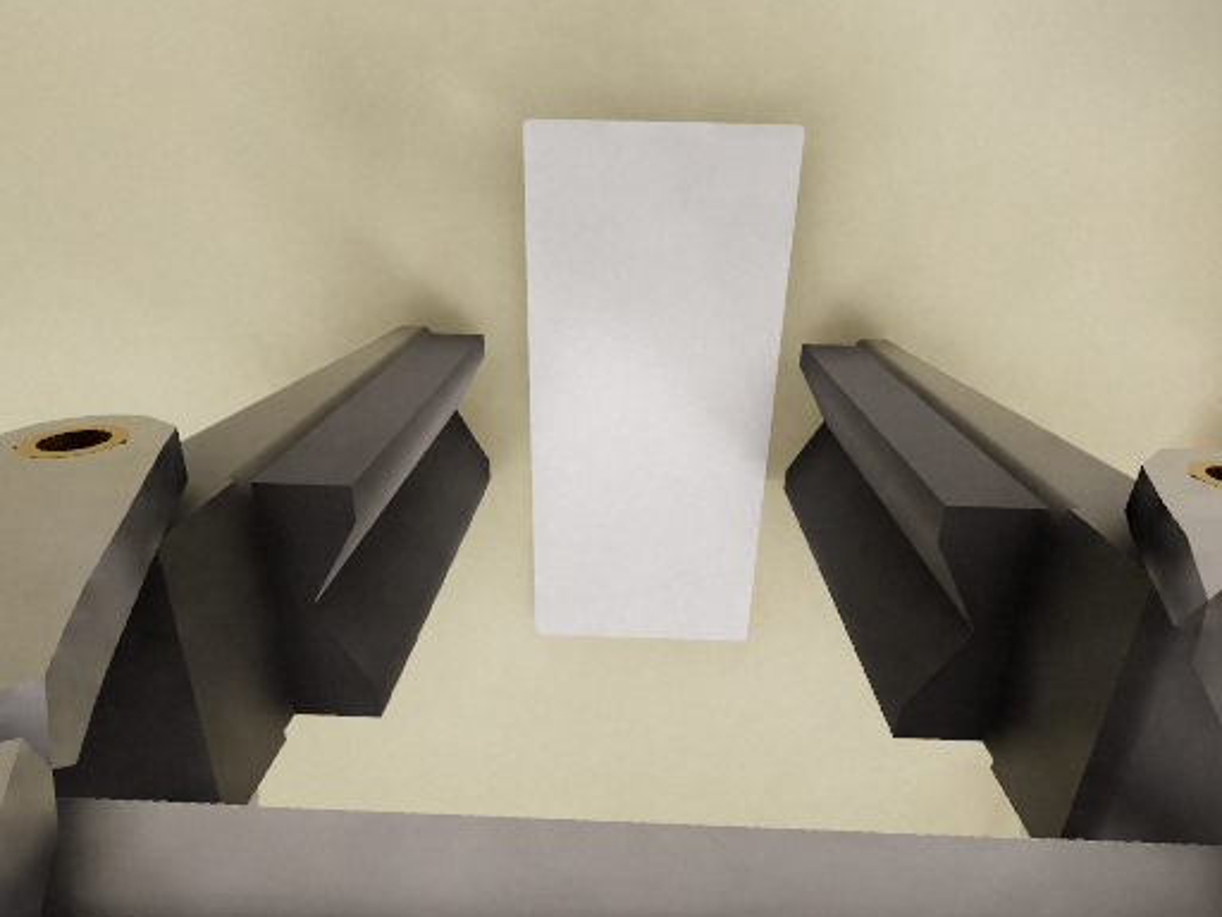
The width across the white card at pixel <616, 282> works out to 0.03 m.
The photo places the white card at pixel <616, 282> at a depth of 0.10 m.
Based on the photo, the length of the white card at pixel <616, 282> is estimated at 0.07 m.
